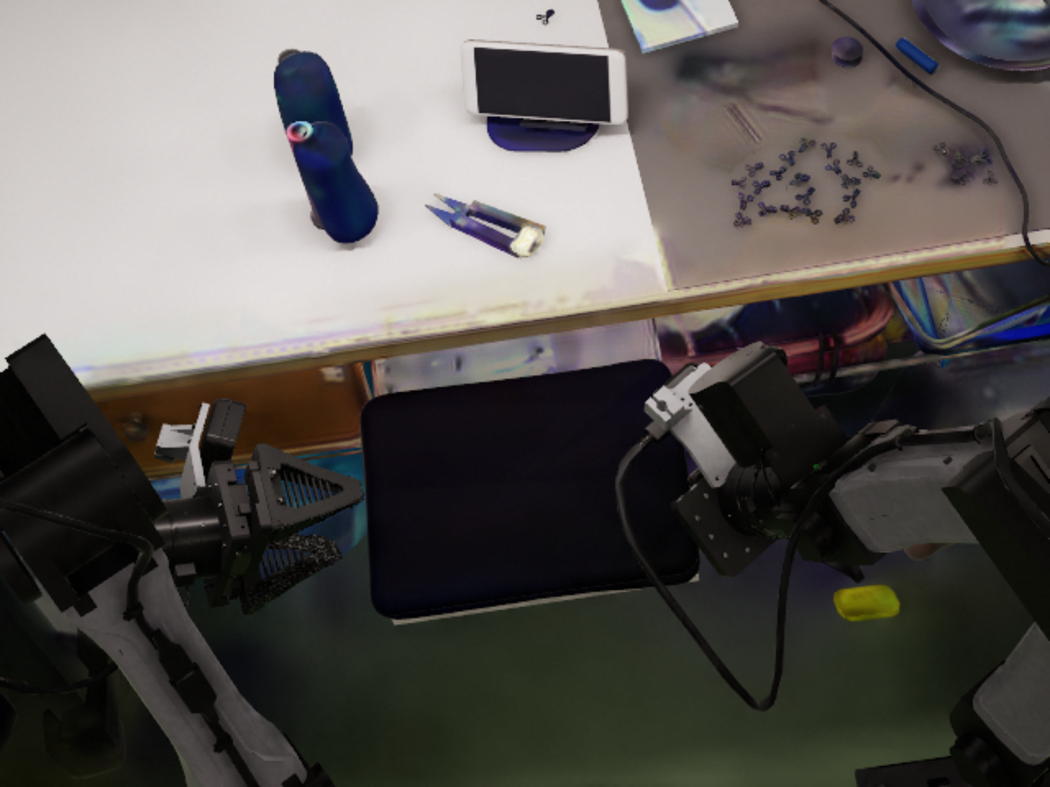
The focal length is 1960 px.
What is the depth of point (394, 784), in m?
2.017
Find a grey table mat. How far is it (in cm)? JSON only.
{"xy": [694, 213], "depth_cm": 142.9}
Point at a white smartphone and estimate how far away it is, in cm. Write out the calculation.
Position in the image: (555, 77)
Edge pixels: (462, 76), (628, 87)
Span in pixels = √((628 - 462)² + (87 - 76)²) = 166 px
Real span ≈ 12.5 cm
Depth = focal length × real span / span in pixels = 1960 × 12.5 / 166 = 147.6 cm
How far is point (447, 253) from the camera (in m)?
1.437
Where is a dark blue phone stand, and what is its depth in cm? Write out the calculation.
Position in the image: (530, 140)
Edge pixels: (487, 132), (590, 140)
Span in pixels = √((590 - 487)² + (140 - 132)²) = 103 px
Real span ≈ 7.9 cm
Depth = focal length × real span / span in pixels = 1960 × 7.9 / 103 = 150.3 cm
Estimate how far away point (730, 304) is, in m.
1.409
